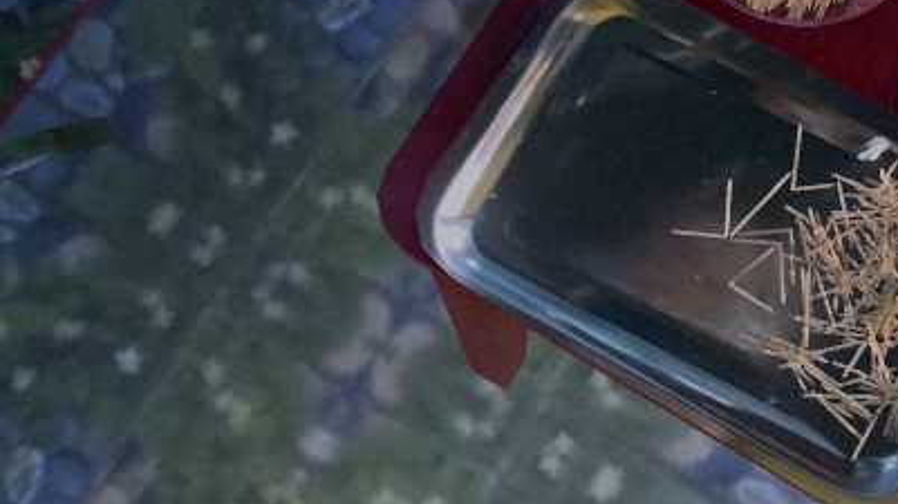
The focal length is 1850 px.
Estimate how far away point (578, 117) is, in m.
1.066
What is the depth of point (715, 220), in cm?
104.8
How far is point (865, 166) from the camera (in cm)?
105.7
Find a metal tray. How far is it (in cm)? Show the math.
Location: (666, 77)
Edges: (642, 393), (830, 80)
Apparent size = √((830 − 642)² + (393 − 80)²) = 365 px
Real size ≈ 21.2 cm
Distance = focal length × real size / apparent size = 1850 × 21.2 / 365 = 107.5 cm
